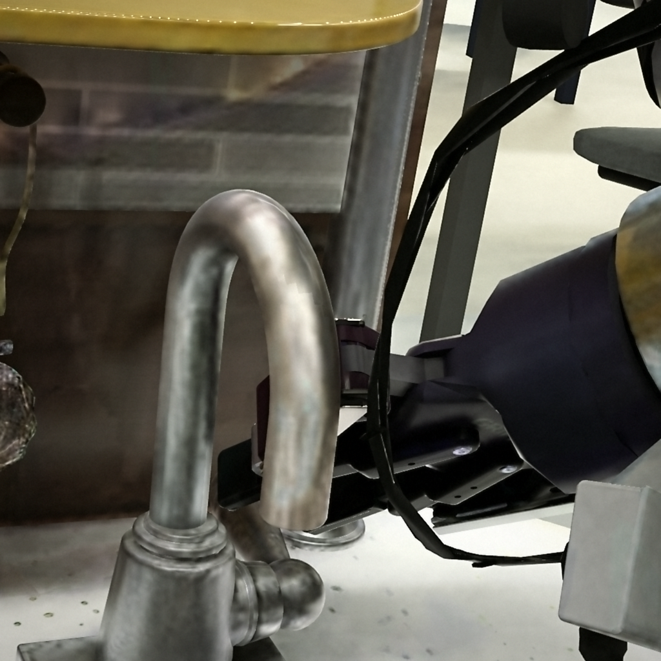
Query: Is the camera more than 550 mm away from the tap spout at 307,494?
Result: nope
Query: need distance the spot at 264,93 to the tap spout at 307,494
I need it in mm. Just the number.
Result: 216
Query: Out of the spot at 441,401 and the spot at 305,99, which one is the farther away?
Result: spot at 305,99
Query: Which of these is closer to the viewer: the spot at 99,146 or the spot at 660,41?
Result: spot at 660,41
